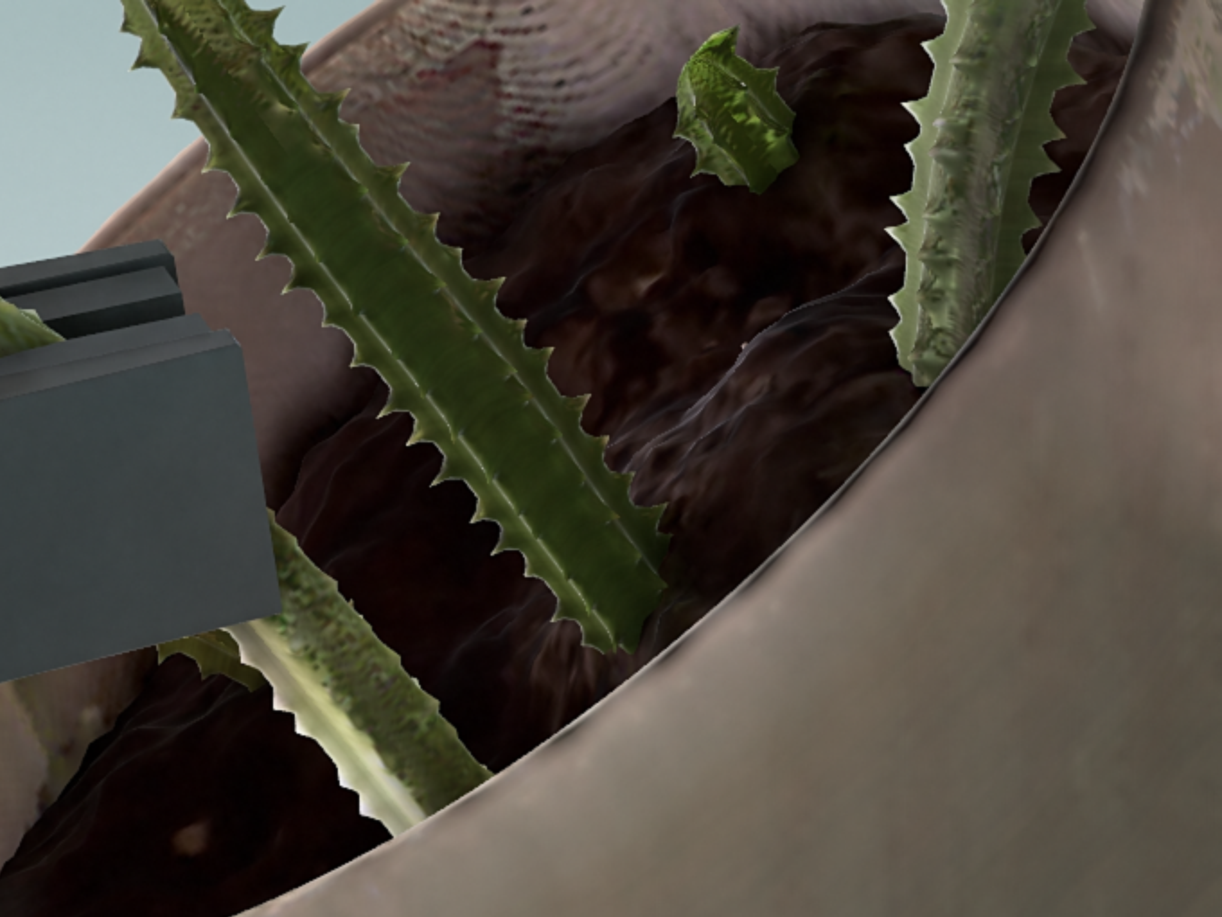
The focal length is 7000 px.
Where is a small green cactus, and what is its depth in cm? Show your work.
Pixel: (739, 126)
Endpoints: (704, 41), (757, 193)
Span in the image = sqrt((757 - 704)**2 + (193 - 41)**2) = 161 px
Real span ~ 1.5 cm
Distance = focal length * real span / span in the image = 7000 * 1.5 / 161 = 65.2 cm
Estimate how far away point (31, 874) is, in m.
0.641
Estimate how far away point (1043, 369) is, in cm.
53.6
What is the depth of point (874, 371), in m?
0.601
